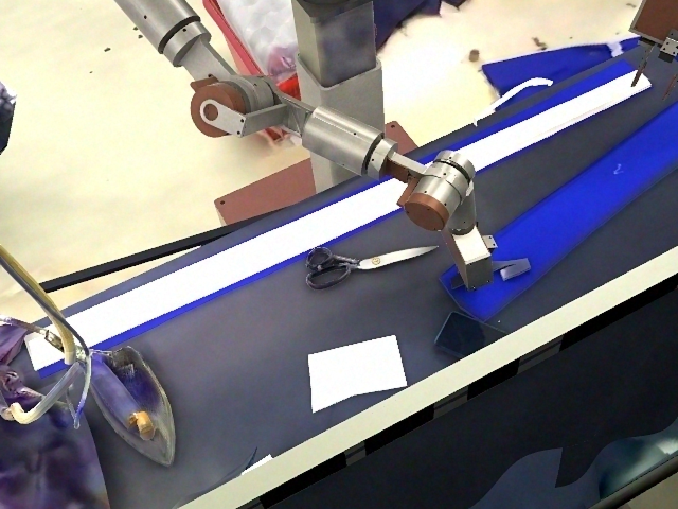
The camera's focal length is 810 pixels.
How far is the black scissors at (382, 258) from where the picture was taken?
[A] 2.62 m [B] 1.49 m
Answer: [B] 1.49 m
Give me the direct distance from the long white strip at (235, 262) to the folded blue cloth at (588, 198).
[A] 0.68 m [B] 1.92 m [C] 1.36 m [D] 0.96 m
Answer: [A] 0.68 m
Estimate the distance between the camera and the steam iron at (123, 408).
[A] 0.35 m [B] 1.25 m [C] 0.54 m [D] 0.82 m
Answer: [B] 1.25 m
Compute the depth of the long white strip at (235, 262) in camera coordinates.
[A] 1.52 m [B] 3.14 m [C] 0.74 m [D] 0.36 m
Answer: [A] 1.52 m
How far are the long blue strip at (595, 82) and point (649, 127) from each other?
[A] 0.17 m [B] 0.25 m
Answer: [A] 0.17 m
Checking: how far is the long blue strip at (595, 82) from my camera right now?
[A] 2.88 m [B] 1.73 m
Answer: [B] 1.73 m
